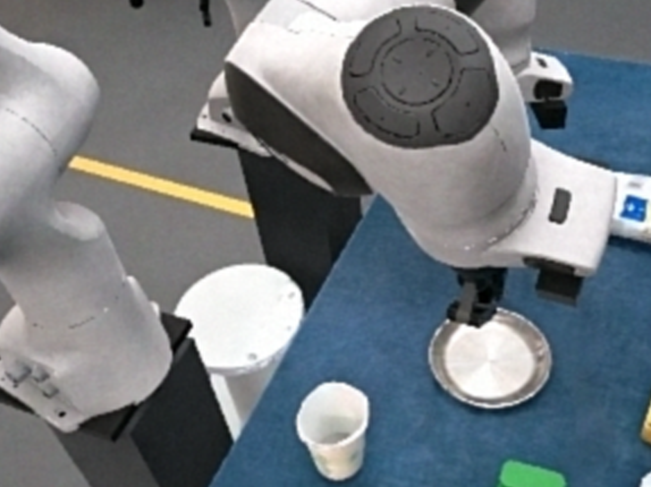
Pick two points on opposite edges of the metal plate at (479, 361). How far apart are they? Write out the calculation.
True size ≈ 13.9 cm
Edges: (433, 375), (548, 345)
Size in pixels = √((548 − 433)² + (375 − 345)²) = 119 px
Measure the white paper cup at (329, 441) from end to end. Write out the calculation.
True size ≈ 9.6 cm
Edges: (324, 475), (338, 382)
Size in pixels = √((338 − 324)² + (475 − 382)²) = 94 px
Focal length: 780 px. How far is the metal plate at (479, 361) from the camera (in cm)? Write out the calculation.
Depth = focal length × true size ÷ size in pixels = 780 × 13.9 ÷ 119 = 91.1 cm
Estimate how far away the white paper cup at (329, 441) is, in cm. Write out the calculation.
Depth = focal length × true size ÷ size in pixels = 780 × 9.6 ÷ 94 = 79.7 cm
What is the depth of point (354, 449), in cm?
78.0
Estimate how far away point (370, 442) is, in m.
0.84
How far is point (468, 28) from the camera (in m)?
0.35
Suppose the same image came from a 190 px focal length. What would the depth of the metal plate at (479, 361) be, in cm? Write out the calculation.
Depth = focal length × true size ÷ size in pixels = 190 × 13.9 ÷ 119 = 22.2 cm
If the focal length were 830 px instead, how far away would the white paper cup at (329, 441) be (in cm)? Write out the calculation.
Depth = focal length × true size ÷ size in pixels = 830 × 9.6 ÷ 94 = 84.8 cm
